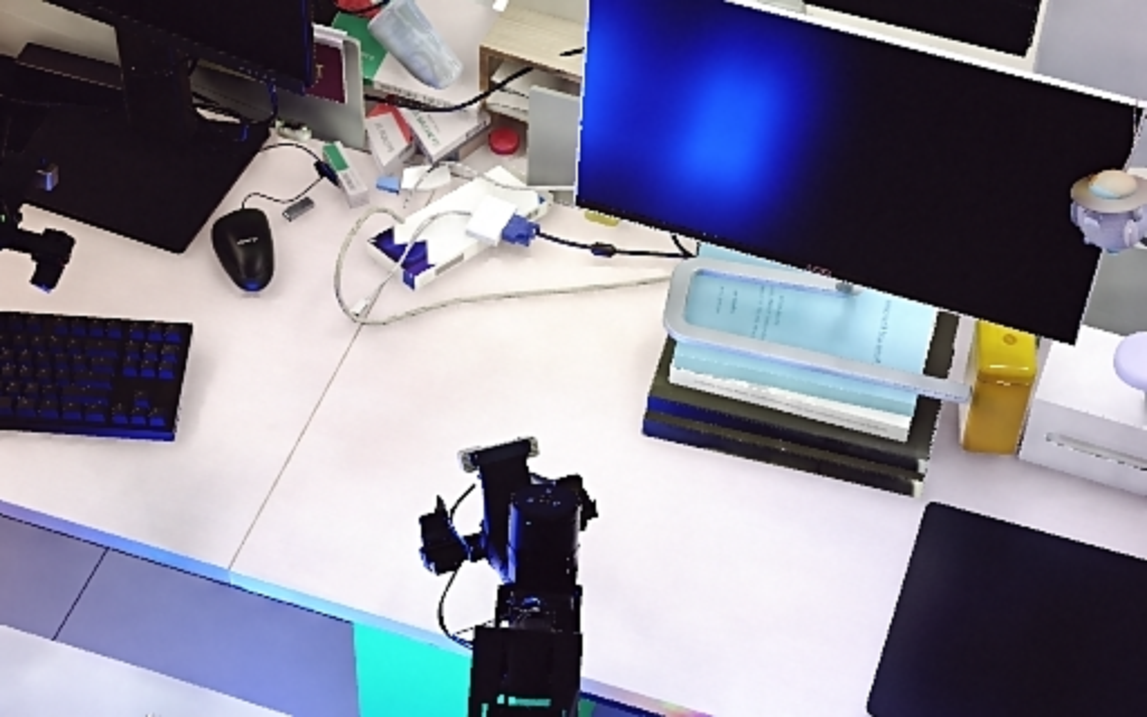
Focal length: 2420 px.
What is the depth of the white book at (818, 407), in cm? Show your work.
Real size: about 24.8 cm
Edges: (669, 370), (909, 430)
Size in the image = sqrt((909 - 669)^2 + (430 - 370)^2) = 247 px
Distance from the camera = focal length * real size / size in the image = 2420 * 24.8 / 247 = 243.0 cm
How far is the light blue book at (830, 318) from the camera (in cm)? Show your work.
Real size: about 24.5 cm
Edges: (692, 288), (927, 339)
Size in the image = sqrt((927 - 692)^2 + (339 - 288)^2) = 240 px
Distance from the camera = focal length * real size / size in the image = 2420 * 24.5 / 240 = 247.0 cm
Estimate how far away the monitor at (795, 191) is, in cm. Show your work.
Real size: about 51.6 cm
Edges: (578, 136), (1097, 269)
Size in the image = sqrt((1097 - 578)^2 + (269 - 136)^2) = 536 px
Distance from the camera = focal length * real size / size in the image = 2420 * 51.6 / 536 = 233.0 cm
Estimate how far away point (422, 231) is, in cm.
263.8
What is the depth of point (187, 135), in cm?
272.1
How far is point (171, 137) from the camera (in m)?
2.724
